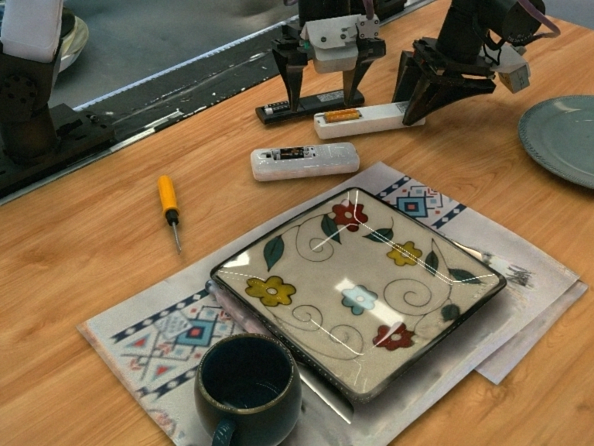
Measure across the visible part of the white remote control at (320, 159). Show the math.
Actual size ≈ 13.2 cm
Opposite edges: (251, 165), (358, 157)
Size in pixels = √((358 − 251)² + (165 − 157)²) = 107 px
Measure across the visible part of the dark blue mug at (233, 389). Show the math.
Actual size ≈ 8.3 cm
Opposite edges: (194, 389), (301, 389)
Size in pixels = 301 − 194 = 107 px
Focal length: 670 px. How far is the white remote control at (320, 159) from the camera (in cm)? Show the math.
Depth = focal length × actual size / size in pixels = 670 × 13.2 / 107 = 82.7 cm
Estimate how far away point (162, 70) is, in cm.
102.5
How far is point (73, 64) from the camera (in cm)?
104.3
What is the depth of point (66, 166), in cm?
84.3
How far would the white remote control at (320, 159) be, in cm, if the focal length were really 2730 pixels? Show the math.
Depth = focal length × actual size / size in pixels = 2730 × 13.2 / 107 = 336.8 cm
